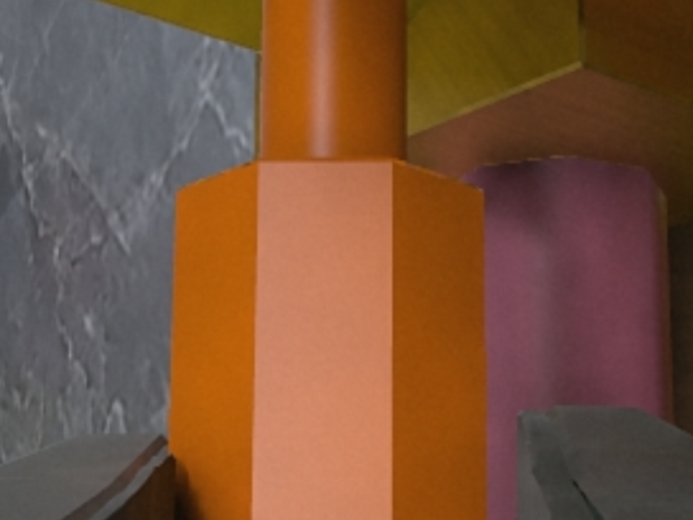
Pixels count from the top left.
Distance (the spot at pixel (x=352, y=21), the spot at pixel (x=658, y=126)) (cm) = 5.4
distance from camera to the spot at pixel (x=620, y=6) (cm) = 11.6
the spot at pixel (x=161, y=480) ↔ the spot at pixel (x=620, y=6) distance (cm) = 6.2
the spot at pixel (x=350, y=396) distance to camera (cm) = 6.5
the spot at pixel (x=498, y=472) or the spot at pixel (x=352, y=21) nearer camera = spot at pixel (x=352, y=21)
camera-to-spot at pixel (x=156, y=233) distance (cm) = 23.8
direct distance the spot at pixel (x=498, y=472)–the spot at pixel (x=350, y=396) (cm) = 6.0
farther target (the spot at pixel (x=658, y=126), the spot at pixel (x=161, y=480)) = spot at pixel (x=658, y=126)
